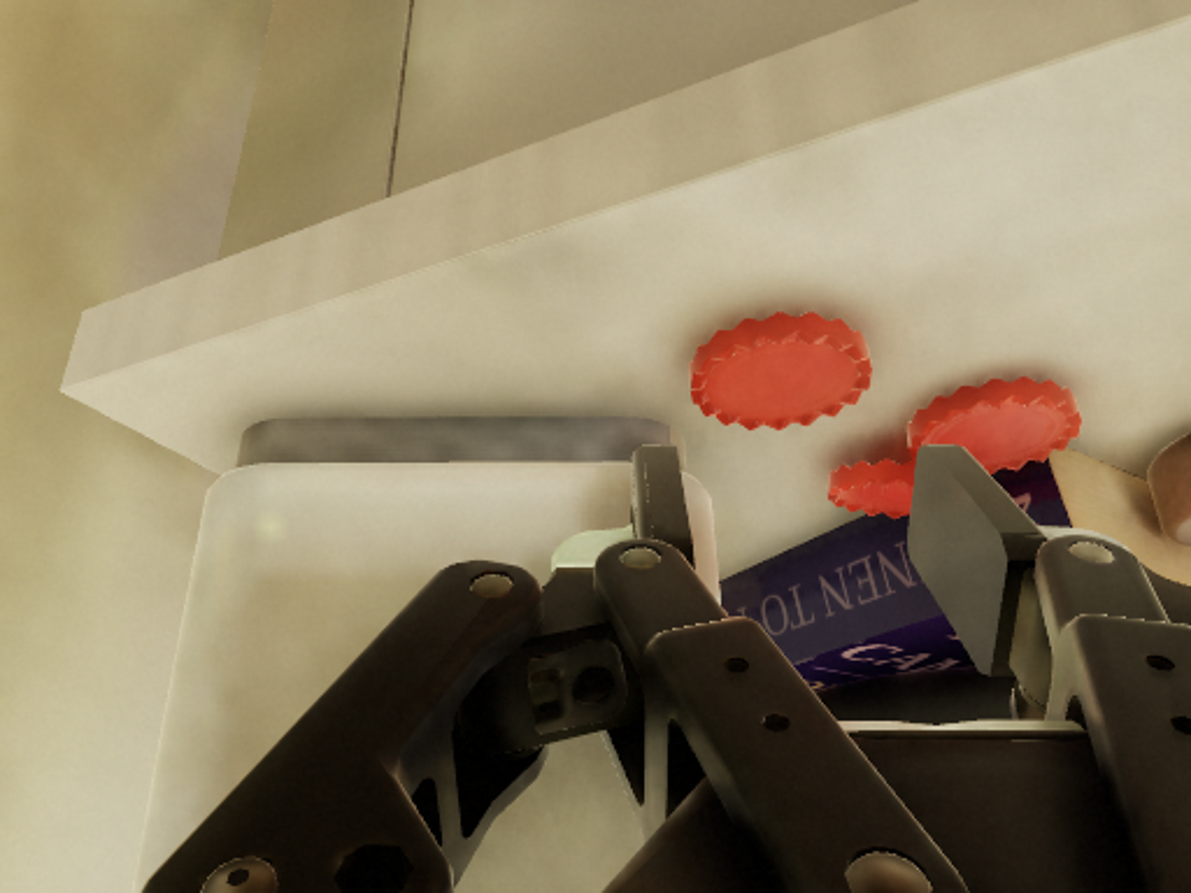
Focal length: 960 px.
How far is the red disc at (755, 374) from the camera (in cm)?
16.5
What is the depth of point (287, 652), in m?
0.165
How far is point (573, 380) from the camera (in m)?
0.181
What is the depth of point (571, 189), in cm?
14.5
